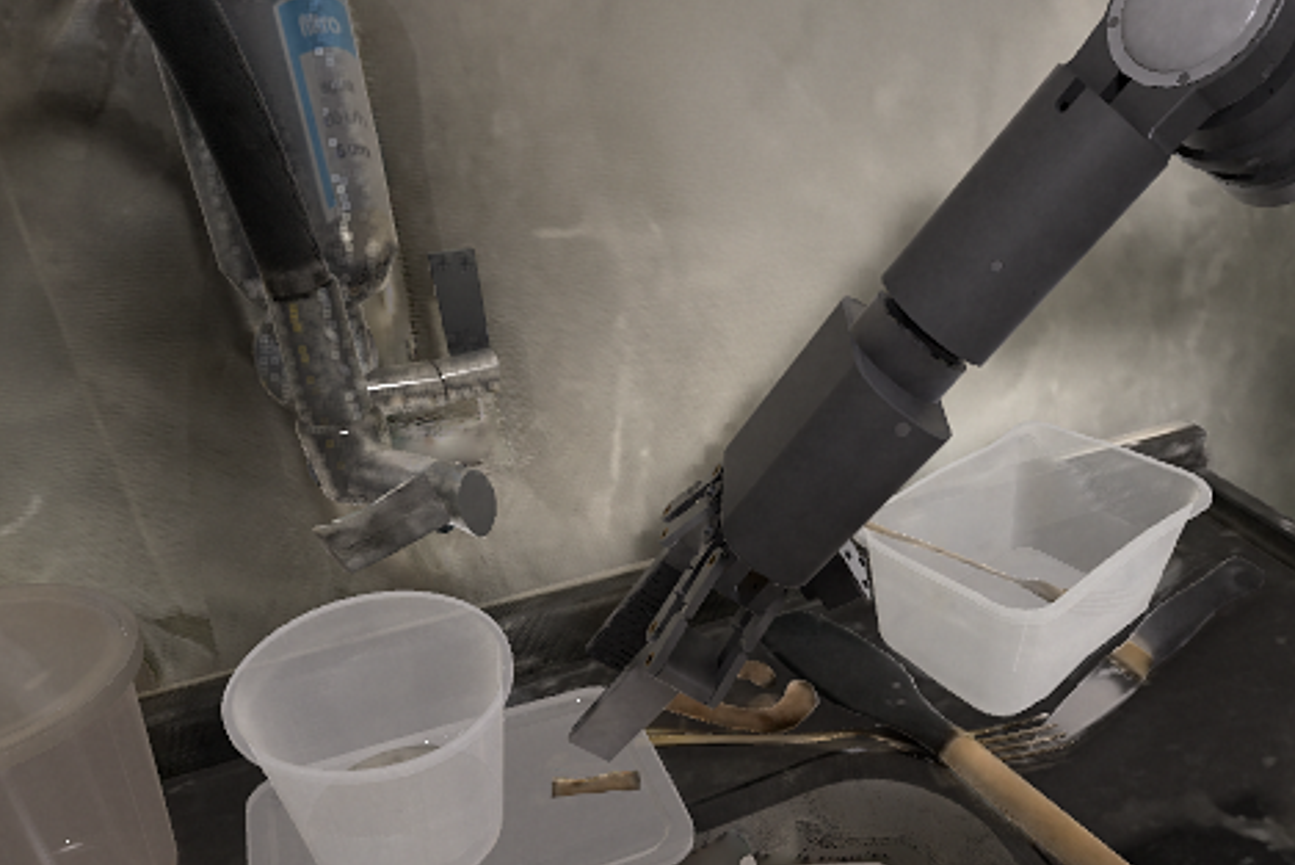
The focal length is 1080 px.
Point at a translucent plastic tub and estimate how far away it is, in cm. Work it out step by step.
Pixel: (412, 681)
Endpoints: (314, 610), (483, 856)
Size in the image = √((483 − 314)² + (856 − 610)²) = 298 px
True size ≈ 12.7 cm
Distance from the camera = focal length × true size ÷ size in the image = 1080 × 12.7 ÷ 298 = 46.0 cm
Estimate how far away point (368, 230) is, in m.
0.375
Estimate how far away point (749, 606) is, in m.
0.401
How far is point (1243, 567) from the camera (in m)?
0.631
